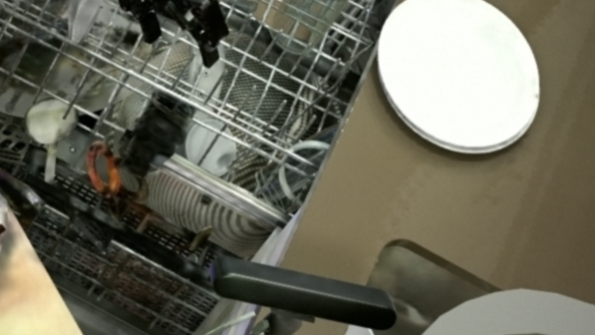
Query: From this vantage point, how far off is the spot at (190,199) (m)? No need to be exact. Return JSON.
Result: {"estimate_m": 4.0}
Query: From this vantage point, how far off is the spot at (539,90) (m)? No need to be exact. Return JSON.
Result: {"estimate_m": 3.6}
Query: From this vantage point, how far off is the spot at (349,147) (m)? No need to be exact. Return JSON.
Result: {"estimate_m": 3.5}
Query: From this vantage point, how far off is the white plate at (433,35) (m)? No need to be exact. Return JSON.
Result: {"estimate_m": 3.6}
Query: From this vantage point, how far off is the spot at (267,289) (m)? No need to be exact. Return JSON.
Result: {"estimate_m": 2.8}
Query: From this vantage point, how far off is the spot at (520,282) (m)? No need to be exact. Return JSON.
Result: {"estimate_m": 3.5}
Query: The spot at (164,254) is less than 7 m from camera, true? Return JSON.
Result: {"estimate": true}
